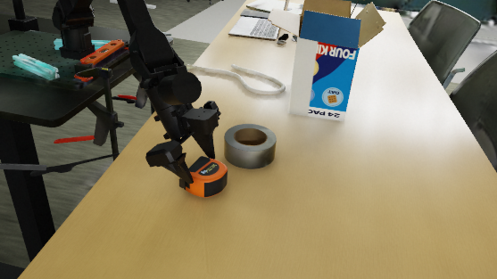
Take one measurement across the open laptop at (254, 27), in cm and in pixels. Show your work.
Physical size ~ 21.7 cm
Opposite edges: (233, 25), (280, 31)
Size in the image = sqrt((280 - 233)**2 + (31 - 25)**2) = 47 px
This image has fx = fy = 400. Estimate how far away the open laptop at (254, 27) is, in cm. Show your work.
Depth = focal length * physical size / size in the image = 400 * 21.7 / 47 = 184.7 cm
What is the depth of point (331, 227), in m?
0.770
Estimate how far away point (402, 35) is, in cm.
203.4
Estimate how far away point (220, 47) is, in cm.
161.5
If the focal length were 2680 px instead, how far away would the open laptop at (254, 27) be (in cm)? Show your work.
Depth = focal length * physical size / size in the image = 2680 * 21.7 / 47 = 1237.4 cm
